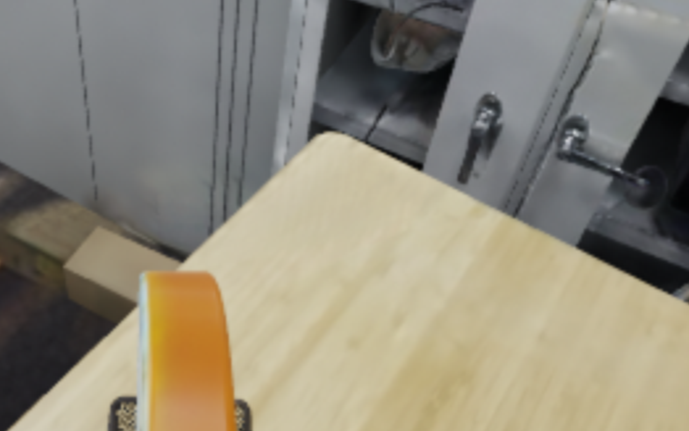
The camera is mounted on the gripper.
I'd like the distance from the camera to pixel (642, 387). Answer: ~1.5ft
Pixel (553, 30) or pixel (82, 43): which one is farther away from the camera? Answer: Pixel (82, 43)
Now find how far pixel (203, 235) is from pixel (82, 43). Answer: ~1.6ft
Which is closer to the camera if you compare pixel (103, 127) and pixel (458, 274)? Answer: Pixel (458, 274)
